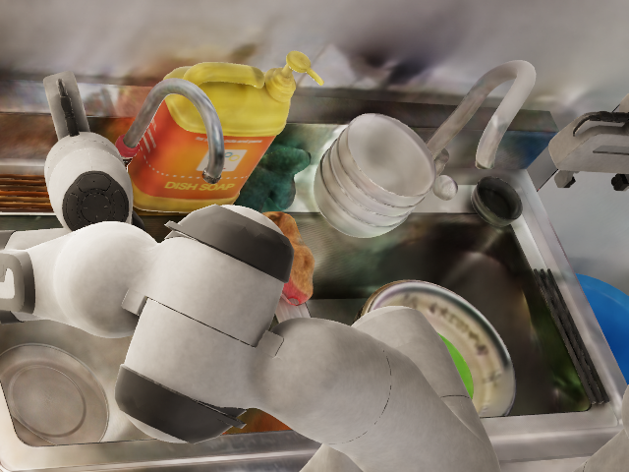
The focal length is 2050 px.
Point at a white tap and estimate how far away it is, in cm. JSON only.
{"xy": [510, 69], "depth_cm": 255.9}
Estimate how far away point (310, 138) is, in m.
2.651
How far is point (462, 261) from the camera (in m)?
2.915
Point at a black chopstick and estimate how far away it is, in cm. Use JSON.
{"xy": [584, 349], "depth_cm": 275.2}
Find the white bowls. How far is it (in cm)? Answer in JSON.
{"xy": [377, 146], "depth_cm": 267.6}
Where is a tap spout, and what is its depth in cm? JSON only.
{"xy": [149, 109], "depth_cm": 239.4}
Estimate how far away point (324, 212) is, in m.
2.635
